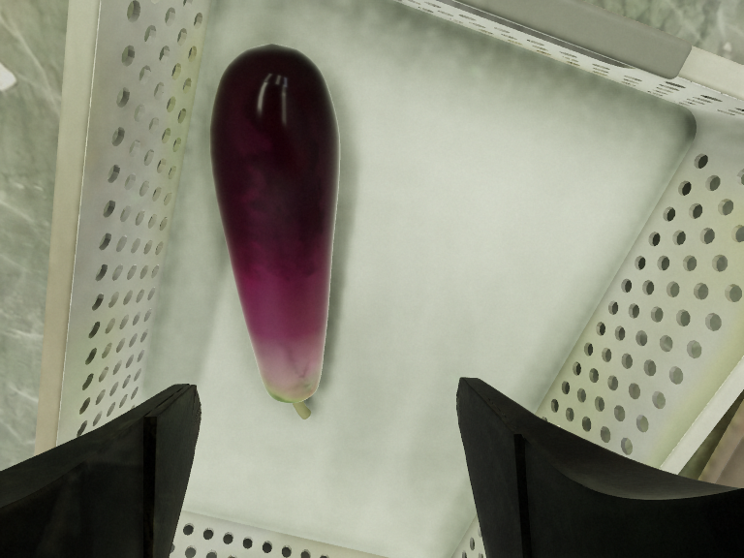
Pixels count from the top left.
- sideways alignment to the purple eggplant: 0.015 metres to the left
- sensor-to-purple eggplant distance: 0.203 metres
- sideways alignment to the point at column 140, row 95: 0.054 metres to the left
